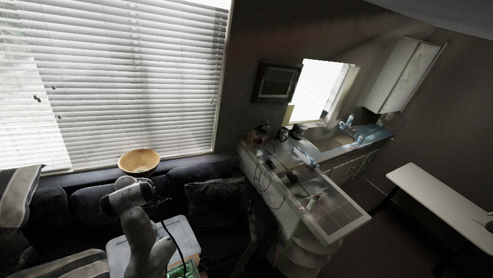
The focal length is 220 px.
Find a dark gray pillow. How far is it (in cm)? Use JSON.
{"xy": [210, 196], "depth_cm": 191.3}
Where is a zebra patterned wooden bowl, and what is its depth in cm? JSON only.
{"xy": [134, 161], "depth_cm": 189.7}
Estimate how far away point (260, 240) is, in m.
2.02
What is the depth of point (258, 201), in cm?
212.6
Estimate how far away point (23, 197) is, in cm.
129.5
